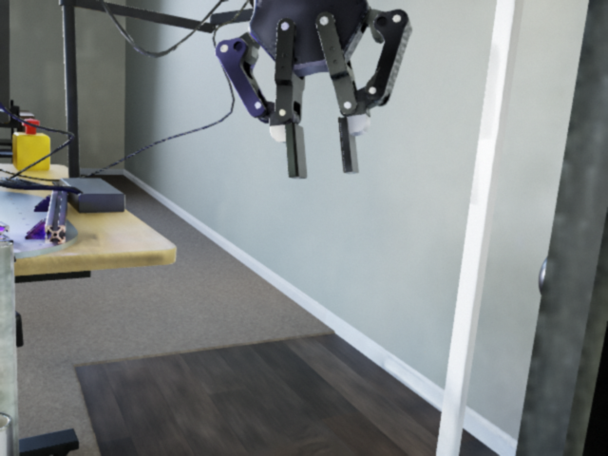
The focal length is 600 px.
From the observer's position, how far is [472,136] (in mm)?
1986

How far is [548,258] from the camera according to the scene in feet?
1.228

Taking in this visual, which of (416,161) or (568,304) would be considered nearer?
(568,304)

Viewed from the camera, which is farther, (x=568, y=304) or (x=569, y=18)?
(x=569, y=18)

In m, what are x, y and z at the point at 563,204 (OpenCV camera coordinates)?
(0.156, -0.014, 0.363)

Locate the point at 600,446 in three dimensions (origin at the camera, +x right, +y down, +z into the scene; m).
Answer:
(0.170, 0.125, 0.346)

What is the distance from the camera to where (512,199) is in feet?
6.046

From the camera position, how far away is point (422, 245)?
223.8 cm

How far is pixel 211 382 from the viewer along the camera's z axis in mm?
2249

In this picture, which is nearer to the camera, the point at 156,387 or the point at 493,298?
the point at 493,298

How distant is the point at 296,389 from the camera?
223.9 centimetres

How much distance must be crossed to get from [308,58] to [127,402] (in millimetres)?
1901

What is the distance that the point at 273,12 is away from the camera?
412 mm

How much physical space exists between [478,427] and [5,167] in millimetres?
1614

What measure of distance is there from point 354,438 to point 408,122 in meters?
1.153

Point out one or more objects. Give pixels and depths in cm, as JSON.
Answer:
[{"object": "power brick", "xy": [91, 201], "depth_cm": 104.4}]

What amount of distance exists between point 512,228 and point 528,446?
154.0 cm

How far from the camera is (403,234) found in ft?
7.677
